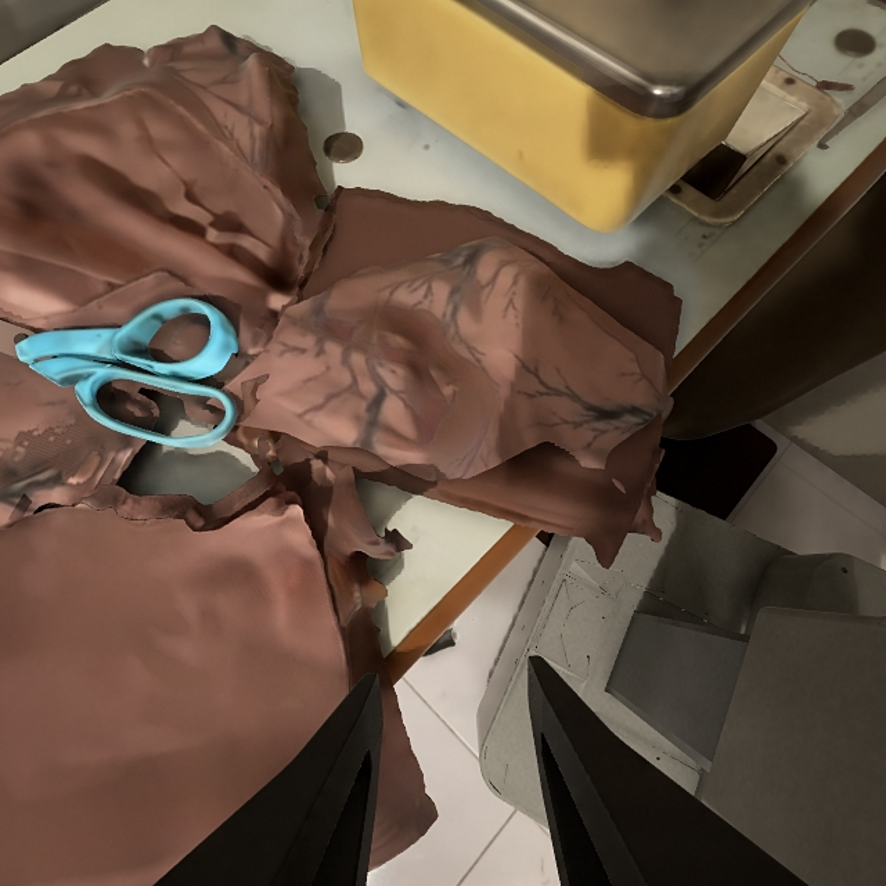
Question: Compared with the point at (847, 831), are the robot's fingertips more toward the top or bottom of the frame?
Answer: top

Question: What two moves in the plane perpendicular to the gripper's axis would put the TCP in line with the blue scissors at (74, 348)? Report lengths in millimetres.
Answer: left by 183 millimetres, then up by 68 millimetres

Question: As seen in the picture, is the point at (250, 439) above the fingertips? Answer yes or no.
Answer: yes

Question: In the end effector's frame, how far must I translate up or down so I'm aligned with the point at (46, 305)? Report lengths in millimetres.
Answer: up by 88 millimetres

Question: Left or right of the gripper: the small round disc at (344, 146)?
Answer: left

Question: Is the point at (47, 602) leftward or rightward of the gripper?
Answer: left

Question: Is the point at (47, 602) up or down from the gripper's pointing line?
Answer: down

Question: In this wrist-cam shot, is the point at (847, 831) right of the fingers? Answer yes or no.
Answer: yes

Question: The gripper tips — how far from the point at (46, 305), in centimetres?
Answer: 25.9 centimetres

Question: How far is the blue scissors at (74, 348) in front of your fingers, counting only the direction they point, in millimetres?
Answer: 134 millimetres

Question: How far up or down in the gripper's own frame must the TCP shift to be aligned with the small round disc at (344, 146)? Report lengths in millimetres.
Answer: up by 187 millimetres

